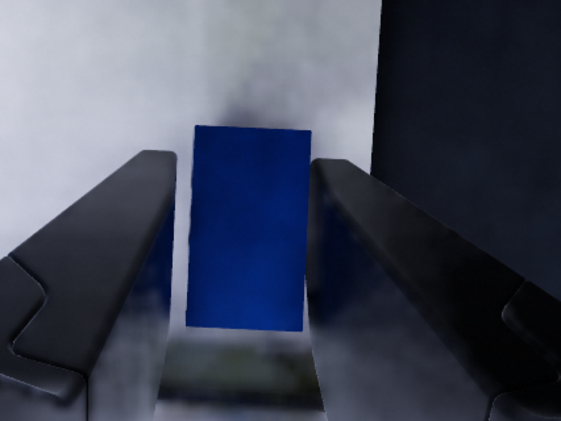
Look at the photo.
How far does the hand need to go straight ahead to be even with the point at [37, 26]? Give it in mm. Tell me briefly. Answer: Close to 22 millimetres.
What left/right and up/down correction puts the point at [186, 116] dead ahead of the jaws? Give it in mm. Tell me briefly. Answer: Shift it 6 millimetres left and 2 millimetres up.
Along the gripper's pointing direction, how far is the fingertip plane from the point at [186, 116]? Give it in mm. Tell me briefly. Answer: 17 millimetres along the approach axis.
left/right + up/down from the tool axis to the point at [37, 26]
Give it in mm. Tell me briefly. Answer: Slide 26 millimetres left and 13 millimetres up.
